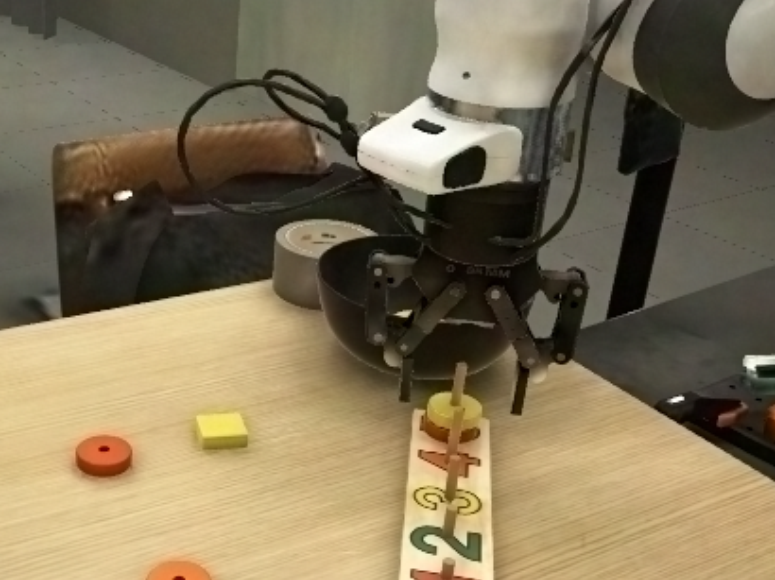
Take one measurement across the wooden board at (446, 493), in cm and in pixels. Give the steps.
Physical size ≈ 5.4 cm
Endpoints: (406, 490), (491, 498)
Apparent size = √((491 − 406)² + (498 − 490)²) = 85 px
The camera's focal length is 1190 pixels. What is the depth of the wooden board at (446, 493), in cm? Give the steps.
Depth = focal length × physical size ÷ apparent size = 1190 × 5.4 ÷ 85 = 75.6 cm
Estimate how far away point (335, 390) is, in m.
0.89
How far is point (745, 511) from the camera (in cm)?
77.7
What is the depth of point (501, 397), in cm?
89.6
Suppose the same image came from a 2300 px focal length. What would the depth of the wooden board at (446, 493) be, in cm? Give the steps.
Depth = focal length × physical size ÷ apparent size = 2300 × 5.4 ÷ 85 = 146.1 cm
